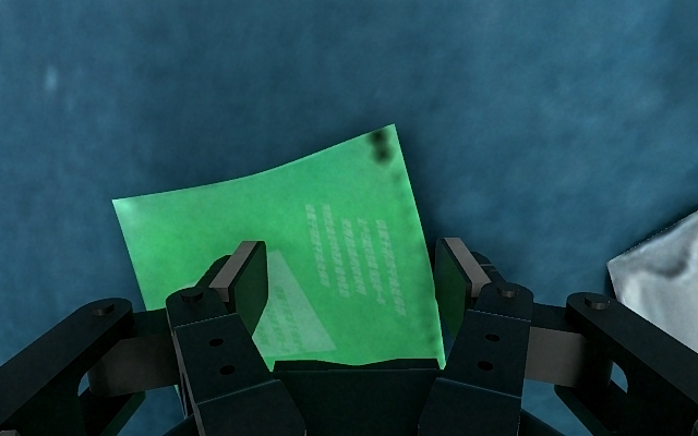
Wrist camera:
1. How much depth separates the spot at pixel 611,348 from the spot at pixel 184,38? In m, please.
0.046 metres more distance.
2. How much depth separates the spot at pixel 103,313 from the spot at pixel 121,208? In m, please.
0.050 metres more distance.
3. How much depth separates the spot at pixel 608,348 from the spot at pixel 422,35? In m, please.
0.046 metres more distance.
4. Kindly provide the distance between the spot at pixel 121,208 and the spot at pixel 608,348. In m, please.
Around 0.143 metres.
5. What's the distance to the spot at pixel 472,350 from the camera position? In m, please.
0.080 metres, roughly.
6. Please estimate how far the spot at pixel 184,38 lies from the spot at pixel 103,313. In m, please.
Roughly 0.083 metres in a straight line.
